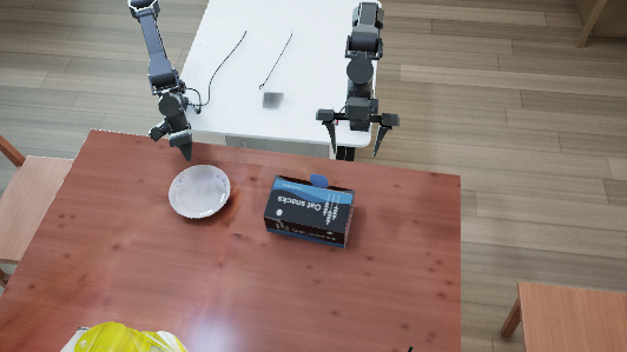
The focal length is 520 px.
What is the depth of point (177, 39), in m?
3.062
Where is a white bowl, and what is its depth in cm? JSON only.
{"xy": [192, 186], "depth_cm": 154.7}
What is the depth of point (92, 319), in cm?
132.3
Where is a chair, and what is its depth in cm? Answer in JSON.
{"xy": [10, 240], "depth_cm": 180.7}
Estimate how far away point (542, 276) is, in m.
2.109
